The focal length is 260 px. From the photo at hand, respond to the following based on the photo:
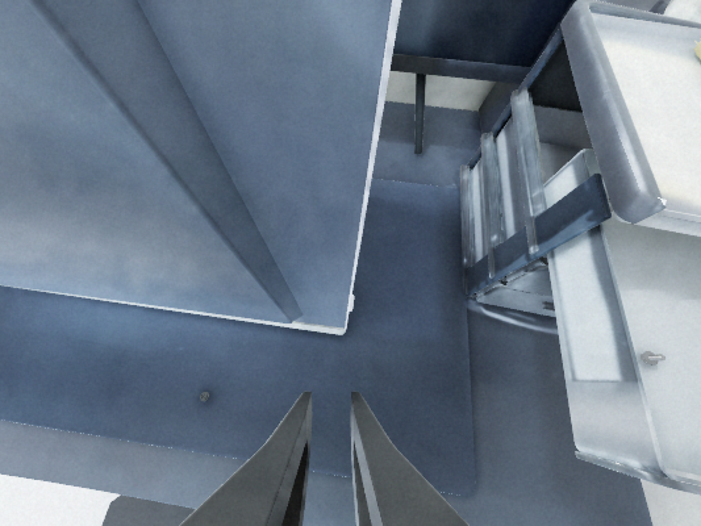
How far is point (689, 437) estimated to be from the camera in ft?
0.474

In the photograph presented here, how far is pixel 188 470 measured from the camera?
20.2 centimetres

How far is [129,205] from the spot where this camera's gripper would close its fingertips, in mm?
90

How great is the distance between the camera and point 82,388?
0.216 metres

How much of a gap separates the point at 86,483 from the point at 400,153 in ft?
1.463

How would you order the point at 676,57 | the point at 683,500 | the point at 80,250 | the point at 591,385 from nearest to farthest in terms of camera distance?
the point at 80,250
the point at 591,385
the point at 676,57
the point at 683,500

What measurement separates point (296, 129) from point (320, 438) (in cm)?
24.0

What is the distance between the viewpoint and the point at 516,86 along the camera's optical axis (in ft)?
1.001

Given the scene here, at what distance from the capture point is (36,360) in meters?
0.221

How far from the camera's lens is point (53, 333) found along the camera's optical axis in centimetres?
23.1

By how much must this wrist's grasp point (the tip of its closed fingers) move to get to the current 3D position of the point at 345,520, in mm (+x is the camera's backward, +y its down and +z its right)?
(-99, 141, 3)

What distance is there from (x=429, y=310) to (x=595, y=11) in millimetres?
257

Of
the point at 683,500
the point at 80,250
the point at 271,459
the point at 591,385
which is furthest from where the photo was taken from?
the point at 683,500

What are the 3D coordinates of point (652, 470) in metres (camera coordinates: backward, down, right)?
(-0.109, 0.081, 0.117)

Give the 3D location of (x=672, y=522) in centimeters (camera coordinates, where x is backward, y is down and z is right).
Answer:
(-21.6, 20.0, 24.7)

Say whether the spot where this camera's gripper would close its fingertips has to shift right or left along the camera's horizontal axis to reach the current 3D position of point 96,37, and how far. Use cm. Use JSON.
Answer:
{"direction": "left", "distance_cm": 2.4}

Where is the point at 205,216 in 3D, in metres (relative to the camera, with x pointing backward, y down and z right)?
(-0.064, -0.012, -0.037)

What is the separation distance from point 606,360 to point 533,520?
0.550 feet

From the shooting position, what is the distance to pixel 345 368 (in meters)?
0.239

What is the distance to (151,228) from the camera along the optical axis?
0.072m

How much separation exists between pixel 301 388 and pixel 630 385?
0.206 m

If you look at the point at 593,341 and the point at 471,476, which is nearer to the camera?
the point at 593,341

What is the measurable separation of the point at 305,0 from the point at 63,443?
13.27 inches

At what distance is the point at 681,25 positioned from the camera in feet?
0.651

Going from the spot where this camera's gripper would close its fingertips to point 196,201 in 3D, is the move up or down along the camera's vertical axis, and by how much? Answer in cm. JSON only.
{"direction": "up", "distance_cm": 6.8}

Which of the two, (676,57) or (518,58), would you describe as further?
(518,58)

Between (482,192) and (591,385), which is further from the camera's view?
(482,192)
